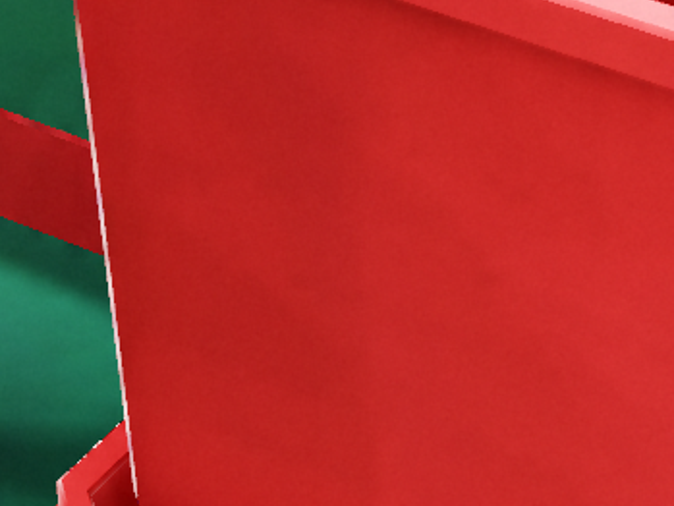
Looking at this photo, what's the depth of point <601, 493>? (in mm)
884 mm.
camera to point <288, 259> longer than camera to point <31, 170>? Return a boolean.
False
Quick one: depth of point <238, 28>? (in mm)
861 mm.
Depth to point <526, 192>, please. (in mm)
839 mm.
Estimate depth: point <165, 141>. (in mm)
899 mm.
